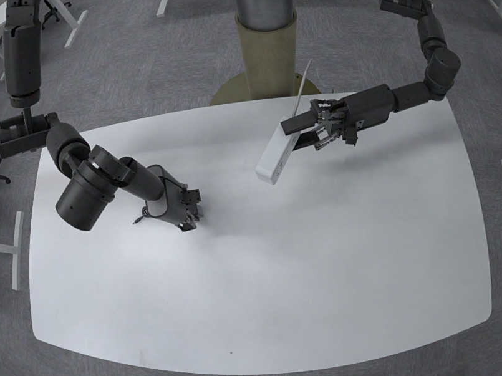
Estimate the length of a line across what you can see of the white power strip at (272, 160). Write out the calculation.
True span ≈ 8.5 cm
Opposite edges: (263, 180), (285, 136)
Apparent span = √((285 − 263)² + (180 − 136)²) = 49 px
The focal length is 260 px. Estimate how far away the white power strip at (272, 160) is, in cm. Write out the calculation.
Distance = focal length × true span / apparent span = 260 × 8.5 / 49 = 45.1 cm
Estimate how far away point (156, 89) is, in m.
1.745
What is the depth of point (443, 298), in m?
0.521
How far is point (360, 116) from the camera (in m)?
0.427
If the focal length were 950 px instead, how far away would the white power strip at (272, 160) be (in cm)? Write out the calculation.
Distance = focal length × true span / apparent span = 950 × 8.5 / 49 = 164.8 cm
